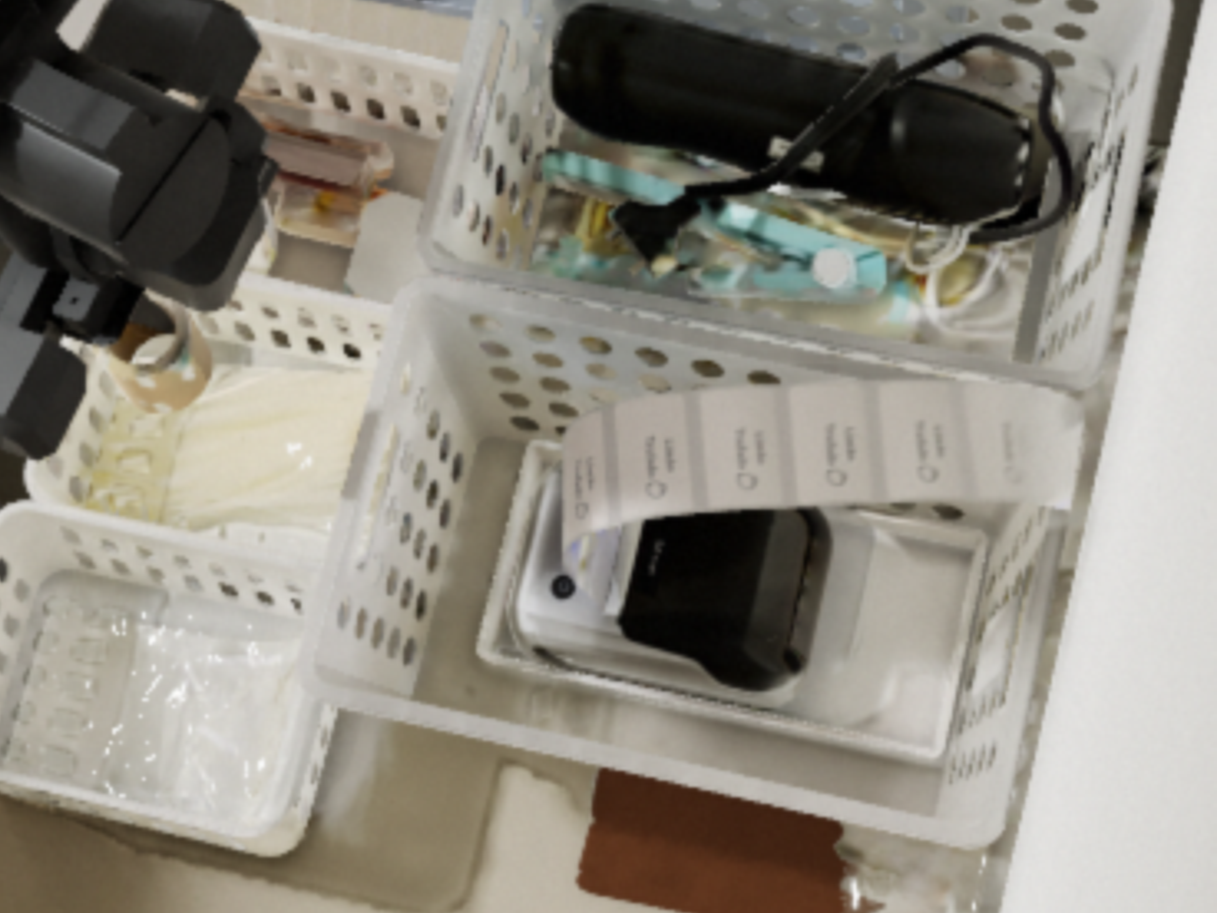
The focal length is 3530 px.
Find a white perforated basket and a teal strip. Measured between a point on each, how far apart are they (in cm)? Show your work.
White perforated basket: at (874, 785), depth: about 152.4 cm
Teal strip: at (841, 266), depth: about 154.5 cm
Offset in the image plane: about 22.5 cm
Depth offset = 154.5 - 152.4 = 2.1 cm
Straight-line distance = sqrt(offset in the image plane^2 + depth offset^2) = sqrt(22.5^2 + 2.1^2) = 22.6 cm
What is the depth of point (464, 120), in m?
1.523
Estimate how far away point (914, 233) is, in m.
1.566
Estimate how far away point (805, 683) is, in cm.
154.1
